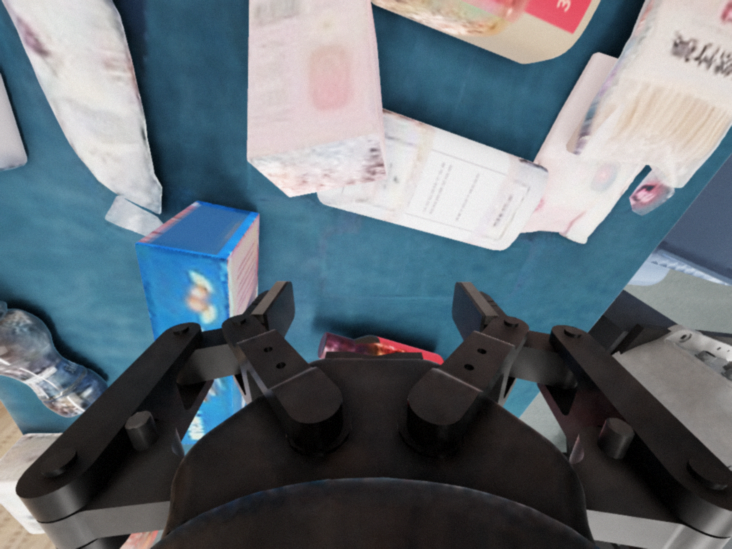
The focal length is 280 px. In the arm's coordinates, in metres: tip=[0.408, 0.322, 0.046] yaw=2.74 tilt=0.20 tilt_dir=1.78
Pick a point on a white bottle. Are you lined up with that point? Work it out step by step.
White bottle: pixel (434, 181)
Spot straight below the gripper: (357, 216)
Error right in the picture ≈ 0.058 m
Error up in the picture ≈ 0.038 m
Picture right, in the arm's axes = (cos(yaw), sin(yaw)) = (cos(2.74), sin(2.74)) = (-0.920, 0.391)
Picture up, in the arm's axes = (-sin(yaw), cos(yaw)) = (-0.391, -0.920)
Move = error right × picture right + error up × picture up = 0.058 × (-0.920, 0.391) + 0.038 × (-0.391, -0.920) = (-0.068, -0.012) m
New position = tip + move = (0.408, 0.322) + (-0.068, -0.012) = (0.340, 0.310) m
Length of the move = √((-0.068)² + (-0.012)²) = 0.069 m
Lined up (within 0.02 m)? 0.069 ≥ 0.02, so no
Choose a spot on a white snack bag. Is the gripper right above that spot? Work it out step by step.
White snack bag: pixel (96, 85)
Spot straight below the gripper: (357, 216)
Error right in the picture ≈ -0.155 m
Error up in the picture ≈ 0.101 m
Picture right, in the arm's axes = (cos(yaw), sin(yaw)) = (cos(2.74), sin(2.74)) = (-0.920, 0.391)
Picture up, in the arm's axes = (-sin(yaw), cos(yaw)) = (-0.391, -0.920)
Move = error right × picture right + error up × picture up = -0.155 × (-0.920, 0.391) + 0.101 × (-0.391, -0.920) = (0.103, -0.154) m
New position = tip + move = (0.408, 0.322) + (0.103, -0.154) = (0.511, 0.168) m
Length of the move = √(0.103² + (-0.154)²) = 0.185 m
Lined up (within 0.02 m)? 0.185 ≥ 0.02, so no
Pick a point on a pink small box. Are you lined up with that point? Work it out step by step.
Pink small box: pixel (310, 114)
Spot straight below the gripper: (357, 216)
Error right in the picture ≈ -0.027 m
Error up in the picture ≈ 0.085 m
Picture right, in the arm's axes = (cos(yaw), sin(yaw)) = (cos(2.74), sin(2.74)) = (-0.920, 0.391)
Picture up, in the arm's axes = (-sin(yaw), cos(yaw)) = (-0.391, -0.920)
Move = error right × picture right + error up × picture up = -0.027 × (-0.920, 0.391) + 0.085 × (-0.391, -0.920) = (-0.008, -0.089) m
New position = tip + move = (0.408, 0.322) + (-0.008, -0.089) = (0.400, 0.233) m
Length of the move = √((-0.008)² + (-0.089)²) = 0.089 m
Lined up (within 0.02 m)? 0.089 ≥ 0.02, so no
